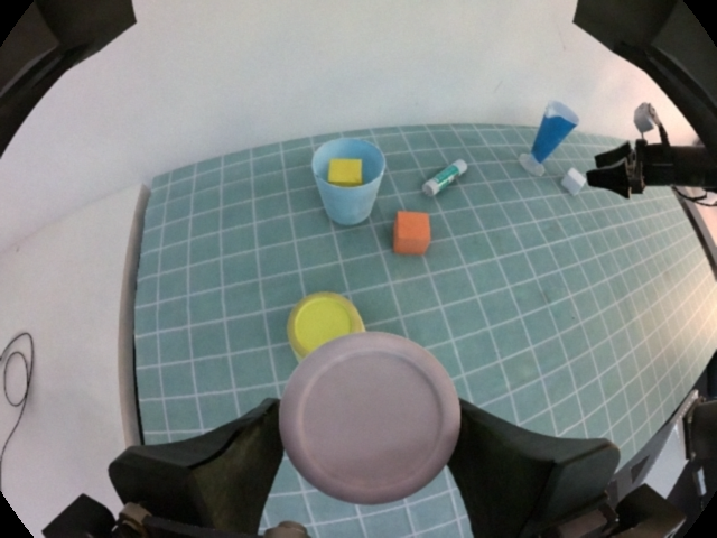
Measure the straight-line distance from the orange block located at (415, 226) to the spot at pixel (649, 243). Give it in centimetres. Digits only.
50.5

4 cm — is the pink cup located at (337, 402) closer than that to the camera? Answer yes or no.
No.

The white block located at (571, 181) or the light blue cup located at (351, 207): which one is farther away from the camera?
white block

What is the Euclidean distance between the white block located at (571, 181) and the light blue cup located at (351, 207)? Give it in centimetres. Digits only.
37.4

